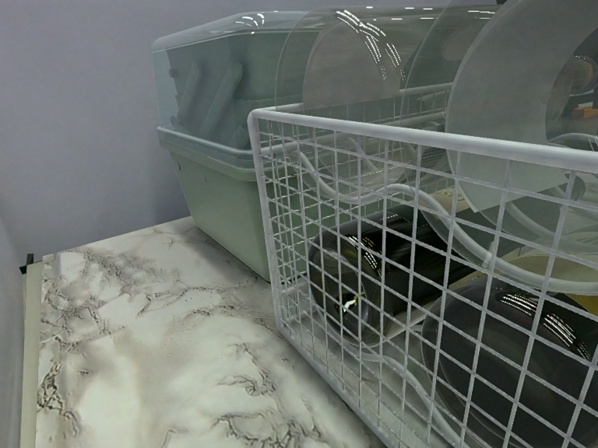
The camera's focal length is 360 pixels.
The distance of the white wire rack near (507,152) from point (93,220) is about 19.4 inches.
Going straight from point (121,200) to point (39,192) covers 3.5 inches.
From where the picture was taken, the white wire rack near (507,152) is about 3.5 inches away.
